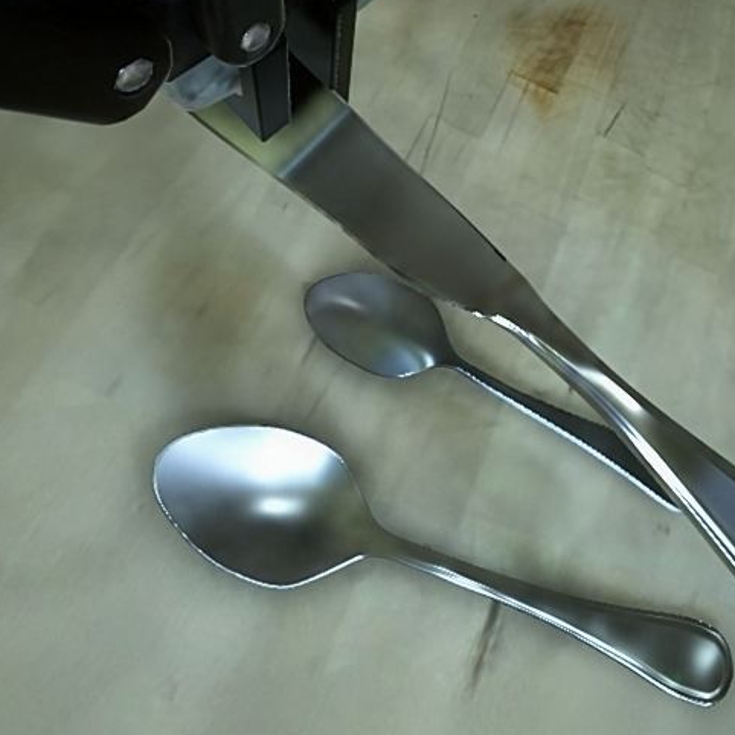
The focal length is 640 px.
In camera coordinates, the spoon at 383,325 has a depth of 215 mm.
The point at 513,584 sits 204 mm from the camera.
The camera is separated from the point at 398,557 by 203 mm.
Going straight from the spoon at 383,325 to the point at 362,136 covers 101 mm.
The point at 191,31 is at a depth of 85 mm.
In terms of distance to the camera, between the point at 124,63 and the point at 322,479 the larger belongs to the point at 322,479.
